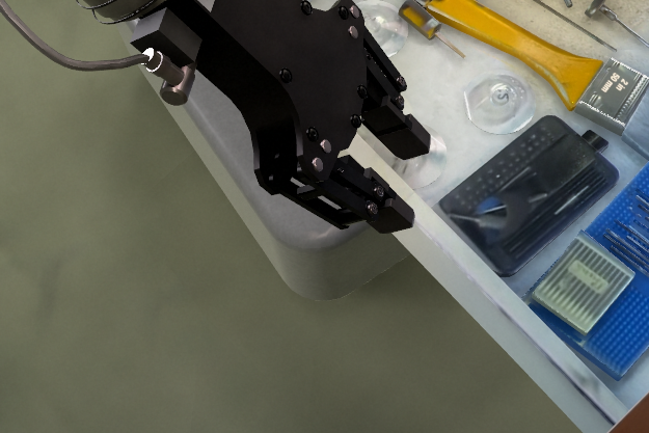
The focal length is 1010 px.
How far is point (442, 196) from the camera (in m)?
0.663
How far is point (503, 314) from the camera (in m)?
0.604
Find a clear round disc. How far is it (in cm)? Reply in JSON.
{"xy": [508, 111], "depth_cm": 68.0}
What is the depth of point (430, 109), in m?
0.687
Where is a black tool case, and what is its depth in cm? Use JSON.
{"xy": [523, 187], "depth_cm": 65.8}
